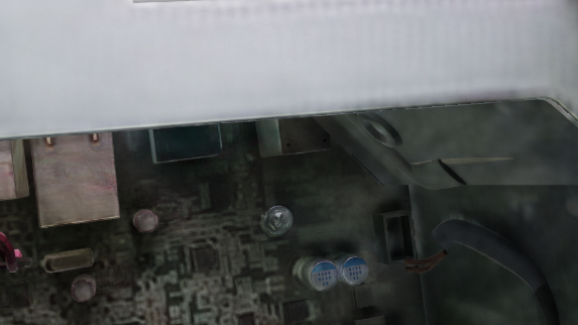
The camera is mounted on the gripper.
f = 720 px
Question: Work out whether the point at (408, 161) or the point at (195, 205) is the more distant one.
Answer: the point at (195, 205)

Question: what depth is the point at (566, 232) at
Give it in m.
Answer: 0.137 m

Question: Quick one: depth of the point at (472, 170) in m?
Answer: 0.119 m

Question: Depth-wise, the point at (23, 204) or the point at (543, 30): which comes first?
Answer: the point at (543, 30)

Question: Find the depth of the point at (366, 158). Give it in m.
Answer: 0.157 m

